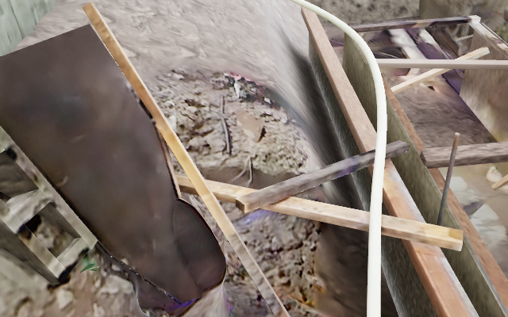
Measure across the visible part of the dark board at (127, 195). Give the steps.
Real size ≈ 57.4 cm
Opposite edges: (26, 47), (197, 298)
Size in pixels = √((197 − 26)² + (298 − 47)²) = 304 px
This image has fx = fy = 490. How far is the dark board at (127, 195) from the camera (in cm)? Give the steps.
Depth = focal length × real size / size in pixels = 490 × 57.4 / 304 = 92.5 cm
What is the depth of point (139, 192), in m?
0.950
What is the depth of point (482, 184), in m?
1.915
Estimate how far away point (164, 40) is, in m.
1.479
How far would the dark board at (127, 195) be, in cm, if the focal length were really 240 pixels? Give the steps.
Depth = focal length × real size / size in pixels = 240 × 57.4 / 304 = 45.3 cm
